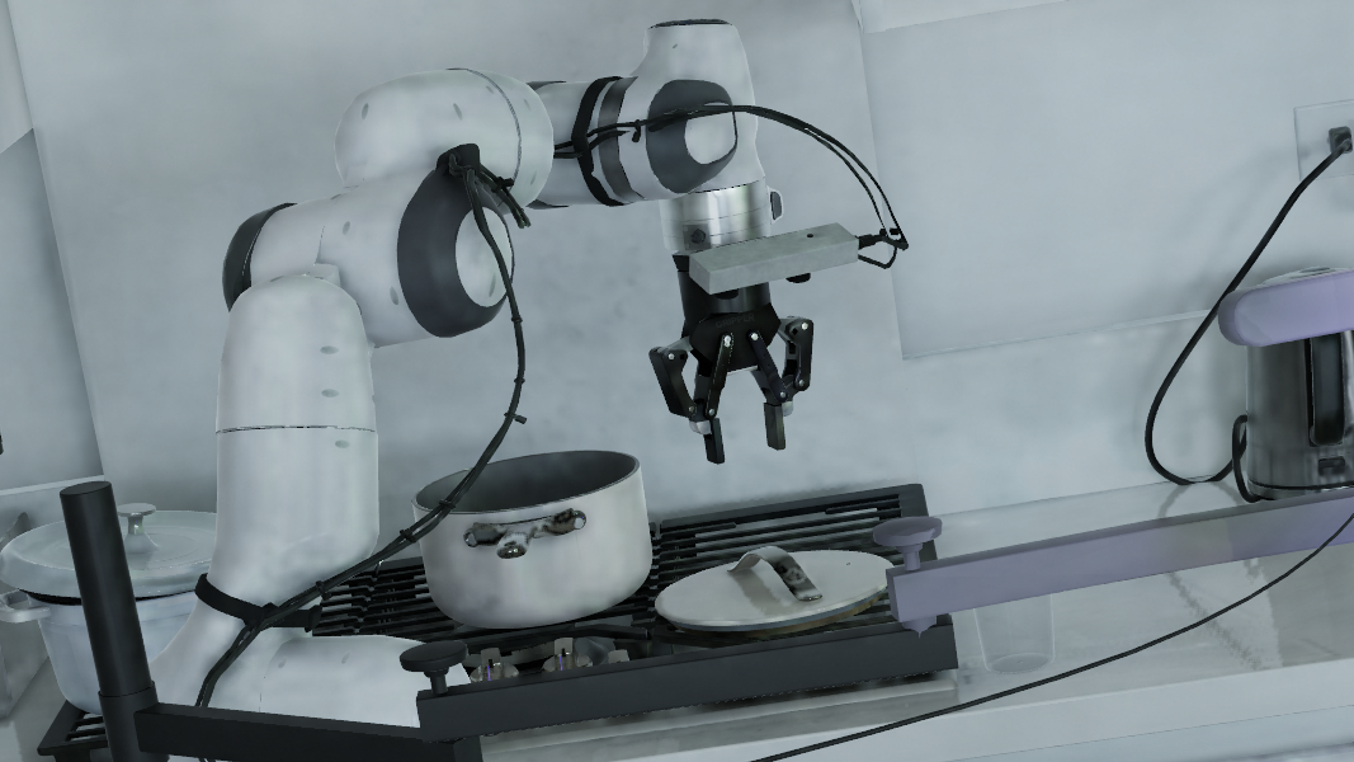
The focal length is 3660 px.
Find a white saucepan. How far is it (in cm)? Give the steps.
Position in the image: (579, 526)
Endpoints: (422, 556), (648, 524)
Size in the image = sqrt((648 - 422)^2 + (556 - 524)^2) = 228 px
Physical size ≈ 19.5 cm
Distance = focal length * physical size / size in the image = 3660 * 19.5 / 228 = 313.0 cm
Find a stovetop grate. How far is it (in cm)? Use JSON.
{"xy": [684, 534], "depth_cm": 335.4}
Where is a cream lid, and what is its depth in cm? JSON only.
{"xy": [736, 589], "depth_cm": 305.3}
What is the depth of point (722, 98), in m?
2.858
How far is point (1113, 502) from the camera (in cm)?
338.8
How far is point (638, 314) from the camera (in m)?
3.401
